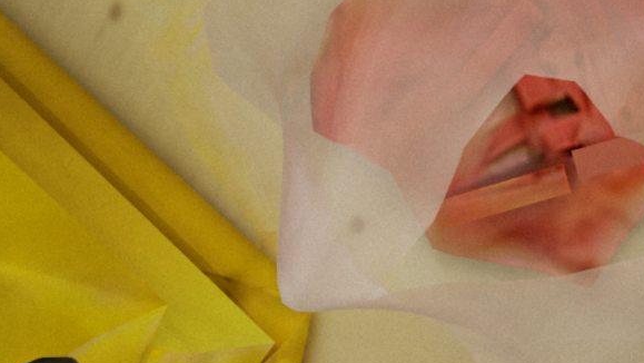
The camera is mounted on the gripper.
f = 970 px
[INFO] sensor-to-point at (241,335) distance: 34.0 cm
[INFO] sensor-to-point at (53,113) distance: 43.4 cm
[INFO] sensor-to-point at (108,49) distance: 44.5 cm
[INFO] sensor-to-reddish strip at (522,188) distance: 32.5 cm
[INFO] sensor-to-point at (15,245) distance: 30.0 cm
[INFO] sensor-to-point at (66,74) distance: 45.7 cm
